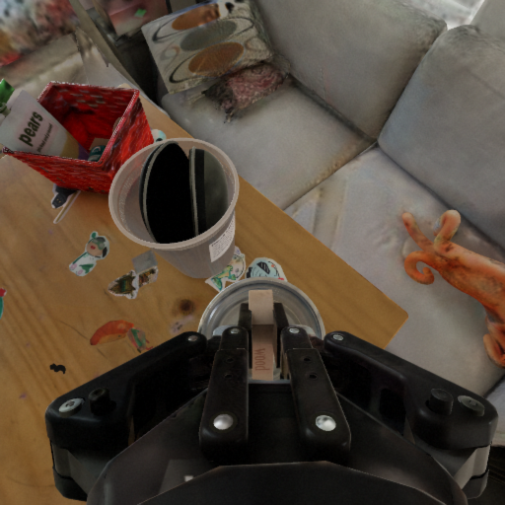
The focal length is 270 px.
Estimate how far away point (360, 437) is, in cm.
7.1
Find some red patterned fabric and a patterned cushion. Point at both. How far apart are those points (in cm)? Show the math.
Red patterned fabric: at (245, 94), depth: about 117.1 cm
Patterned cushion: at (179, 52), depth: about 110.5 cm
Difference across the image: about 29.6 cm
Depth difference = 117.1 - 110.5 = 6.6 cm
Straight-line distance = sqrt(difference across the image^2 + depth difference^2) = sqrt(29.6^2 + 6.6^2) = 30.3 cm
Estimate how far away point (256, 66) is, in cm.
121.6
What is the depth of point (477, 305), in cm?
87.7
